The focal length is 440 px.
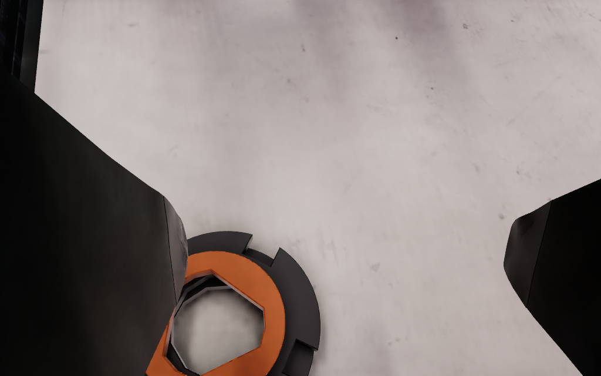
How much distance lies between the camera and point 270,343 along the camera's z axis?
14.2 cm

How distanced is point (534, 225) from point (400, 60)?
153 mm

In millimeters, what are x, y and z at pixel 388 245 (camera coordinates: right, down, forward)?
(36, 24, 180)

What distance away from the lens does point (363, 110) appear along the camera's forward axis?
0.207 meters

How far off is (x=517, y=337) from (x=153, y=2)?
0.737 feet

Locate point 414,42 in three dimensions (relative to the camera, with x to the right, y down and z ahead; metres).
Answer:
(0.059, -0.076, 0.229)

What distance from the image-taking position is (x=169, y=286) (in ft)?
0.280

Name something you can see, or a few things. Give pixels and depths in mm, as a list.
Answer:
- orange ring (243, 277): 150 mm

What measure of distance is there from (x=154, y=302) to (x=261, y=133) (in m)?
0.127

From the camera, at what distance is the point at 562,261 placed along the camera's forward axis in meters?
0.078

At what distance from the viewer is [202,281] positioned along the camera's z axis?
0.516 feet

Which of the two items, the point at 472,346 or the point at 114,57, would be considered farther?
the point at 114,57

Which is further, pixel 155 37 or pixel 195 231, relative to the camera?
pixel 155 37

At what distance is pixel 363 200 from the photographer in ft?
0.615

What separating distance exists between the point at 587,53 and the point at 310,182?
0.173 meters

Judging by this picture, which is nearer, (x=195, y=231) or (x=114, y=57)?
(x=195, y=231)

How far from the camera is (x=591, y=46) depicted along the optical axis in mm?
240

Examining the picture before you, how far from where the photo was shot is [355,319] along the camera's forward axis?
166 mm
